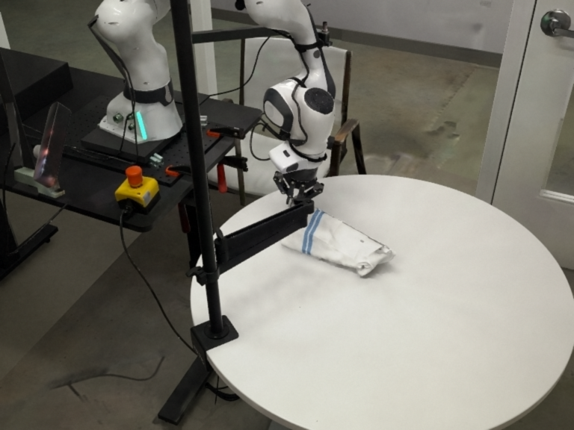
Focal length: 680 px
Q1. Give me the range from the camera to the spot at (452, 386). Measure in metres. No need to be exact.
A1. Close to 1.4 metres.

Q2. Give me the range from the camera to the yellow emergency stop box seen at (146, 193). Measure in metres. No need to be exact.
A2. Close to 1.6 metres.

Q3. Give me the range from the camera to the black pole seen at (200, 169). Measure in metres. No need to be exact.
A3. Close to 1.2 metres.

